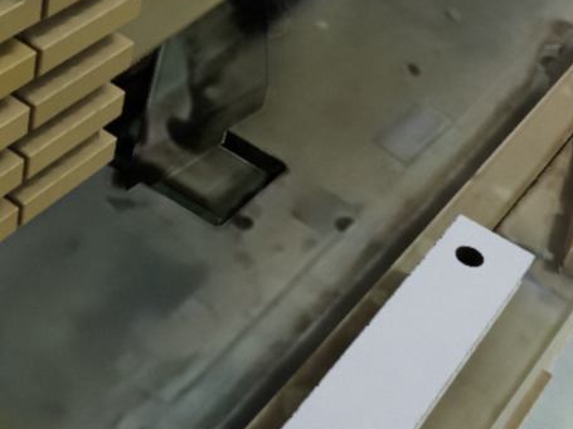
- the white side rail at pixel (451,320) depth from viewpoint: 30.8 centimeters.
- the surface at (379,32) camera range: 51.9 centimeters.
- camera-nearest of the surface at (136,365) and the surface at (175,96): The surface at (136,365).
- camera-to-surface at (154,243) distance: 39.4 centimeters.
